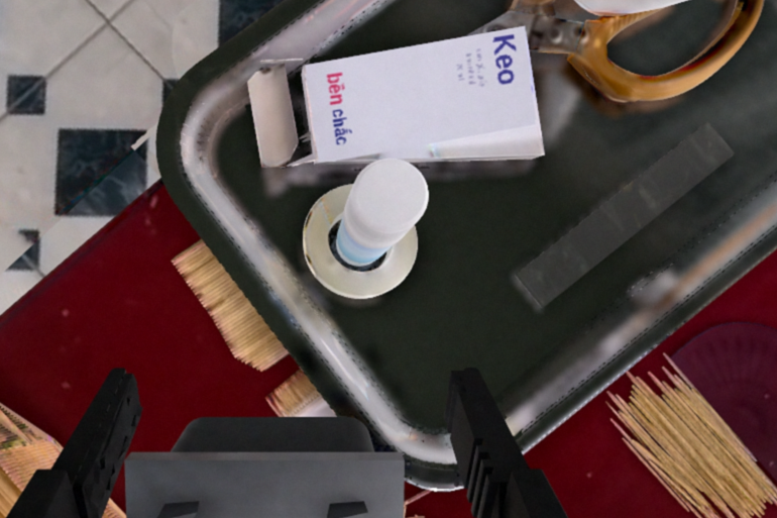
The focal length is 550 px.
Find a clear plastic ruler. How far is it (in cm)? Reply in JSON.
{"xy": [701, 153], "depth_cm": 25.2}
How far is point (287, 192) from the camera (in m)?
0.250
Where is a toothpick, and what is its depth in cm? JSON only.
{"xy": [700, 465], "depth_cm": 24.5}
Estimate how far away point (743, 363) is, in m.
0.248
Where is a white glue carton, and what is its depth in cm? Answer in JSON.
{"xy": [453, 102], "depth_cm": 23.7}
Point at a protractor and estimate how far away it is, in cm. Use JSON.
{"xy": [774, 370], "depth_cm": 24.8}
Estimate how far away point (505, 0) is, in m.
0.259
